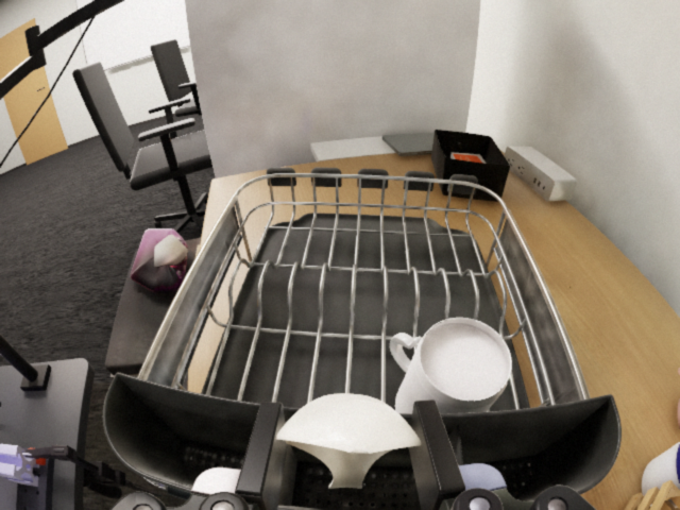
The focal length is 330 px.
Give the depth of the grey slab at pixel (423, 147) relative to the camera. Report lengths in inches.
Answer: 28.8
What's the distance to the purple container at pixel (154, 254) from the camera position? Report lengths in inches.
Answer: 27.3
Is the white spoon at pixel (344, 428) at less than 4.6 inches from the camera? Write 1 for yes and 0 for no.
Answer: 1
